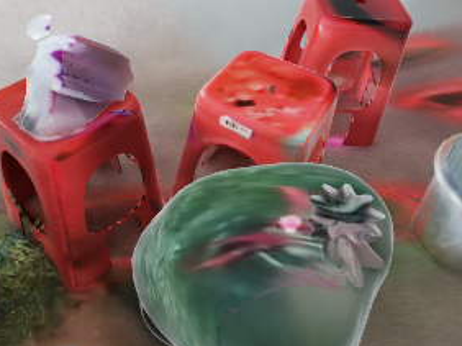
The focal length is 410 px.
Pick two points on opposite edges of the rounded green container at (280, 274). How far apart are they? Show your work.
Physical span ≈ 37.4 cm
Opposite edges: (142, 233), (367, 318)
Span in the image = sqrt((367 - 142)^2 + (318 - 233)^2) = 241 px
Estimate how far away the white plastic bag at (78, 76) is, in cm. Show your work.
Physical span ≈ 23.4 cm
Opposite edges: (49, 136), (96, 41)
Span in the image = sqrt((96 - 49)^2 + (136 - 41)^2) = 106 px
Distance from the camera = focal length * physical span / span in the image = 410 * 23.4 / 106 = 90.5 cm
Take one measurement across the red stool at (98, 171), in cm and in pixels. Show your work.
Physical span ≈ 43.8 cm
Opposite edges: (3, 194), (153, 159)
Span in the image = sqrt((153 - 3)^2 + (194 - 159)^2) = 154 px
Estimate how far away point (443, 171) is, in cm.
107.5
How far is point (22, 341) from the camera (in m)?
1.02
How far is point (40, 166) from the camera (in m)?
0.85
